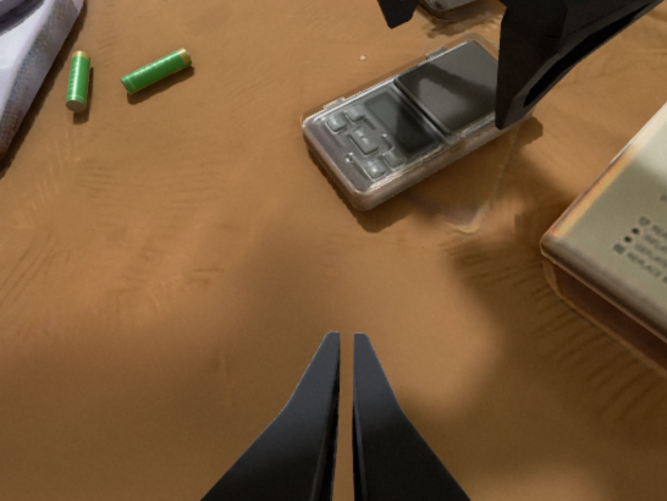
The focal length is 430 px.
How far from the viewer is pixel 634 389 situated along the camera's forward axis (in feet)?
0.598

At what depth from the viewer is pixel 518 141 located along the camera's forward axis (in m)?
0.241

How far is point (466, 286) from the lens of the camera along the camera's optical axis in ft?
0.671

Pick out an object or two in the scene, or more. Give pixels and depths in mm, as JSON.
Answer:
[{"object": "silver pocket scale", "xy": [360, 155], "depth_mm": 217}, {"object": "green battery", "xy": [81, 59], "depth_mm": 267}]

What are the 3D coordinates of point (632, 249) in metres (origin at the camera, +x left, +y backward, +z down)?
(-0.123, -0.178, 0.000)

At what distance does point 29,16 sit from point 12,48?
0.029 meters

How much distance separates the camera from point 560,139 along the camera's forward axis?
24.0 cm

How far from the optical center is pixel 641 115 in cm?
24.6

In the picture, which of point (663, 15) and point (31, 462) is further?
point (663, 15)

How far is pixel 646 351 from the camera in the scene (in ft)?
0.620

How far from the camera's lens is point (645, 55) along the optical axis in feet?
0.876

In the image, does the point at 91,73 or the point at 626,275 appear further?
the point at 91,73

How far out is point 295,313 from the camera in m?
0.201

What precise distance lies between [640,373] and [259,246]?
0.588 feet

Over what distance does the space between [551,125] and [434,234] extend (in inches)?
3.97

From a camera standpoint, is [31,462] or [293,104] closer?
[31,462]

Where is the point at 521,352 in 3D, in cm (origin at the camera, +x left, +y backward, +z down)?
(-8.2, -19.0, 4.5)

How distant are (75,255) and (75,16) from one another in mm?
186
